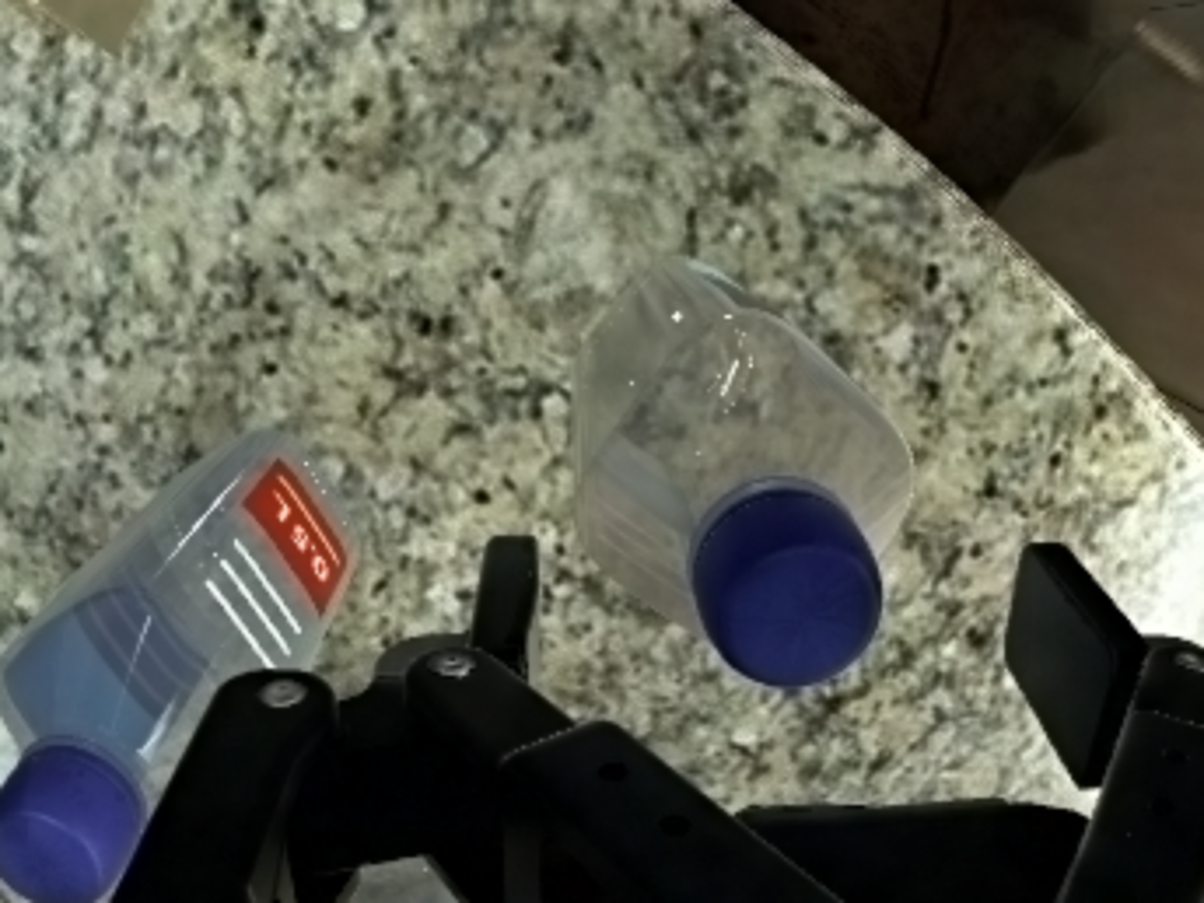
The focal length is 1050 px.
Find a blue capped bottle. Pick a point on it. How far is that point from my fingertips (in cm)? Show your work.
Where the fingertips would meet: pixel (770, 570), depth ≈ 17.1 cm
Blue capped bottle: pixel (722, 393), depth ≈ 19.2 cm
Forward = object depth - fingertip depth = 19.2 - 17.1 = 2.1 cm
Right of the fingertips ≈ -0.6 cm
Down from the fingertips ≈ -3.2 cm
Total distance = √(forward² + right² + down²) = √(2.1² + (-0.6)² + (-3.2)²) = 3.9 cm
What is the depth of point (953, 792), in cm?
40.3
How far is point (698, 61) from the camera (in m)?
0.29
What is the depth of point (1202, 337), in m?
0.61
